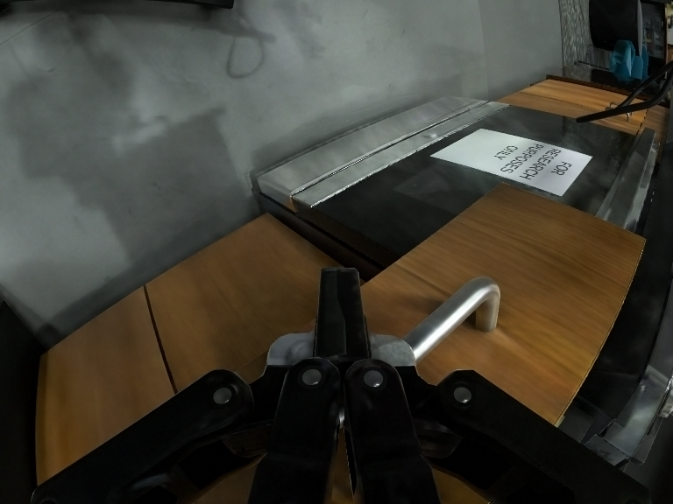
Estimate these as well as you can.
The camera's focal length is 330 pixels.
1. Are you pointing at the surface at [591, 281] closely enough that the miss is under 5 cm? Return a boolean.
false
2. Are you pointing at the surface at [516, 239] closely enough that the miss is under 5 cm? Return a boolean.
false
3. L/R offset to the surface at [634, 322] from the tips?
Around 30.4 cm to the right.
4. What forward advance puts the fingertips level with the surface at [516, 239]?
6.3 cm more.
